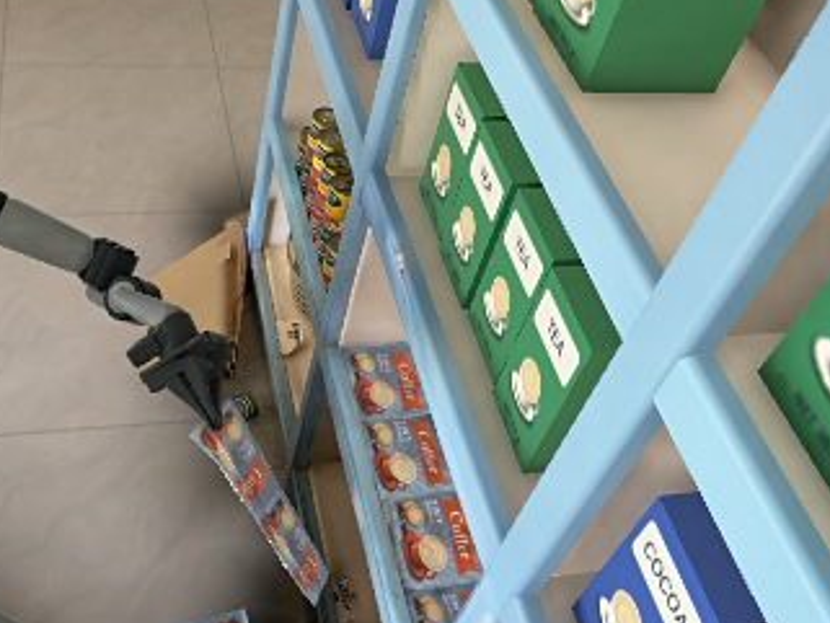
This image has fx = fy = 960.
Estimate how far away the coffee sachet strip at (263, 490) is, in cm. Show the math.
Physical span ≈ 22.7 cm
Edge pixels: (220, 430), (327, 578)
Span in pixels = sqrt((327 - 220)^2 + (578 - 430)^2) = 183 px
Distance = focal length * physical span / span in pixels = 960 * 22.7 / 183 = 119.1 cm
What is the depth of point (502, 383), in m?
1.000
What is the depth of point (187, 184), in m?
2.464
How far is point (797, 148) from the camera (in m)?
0.492
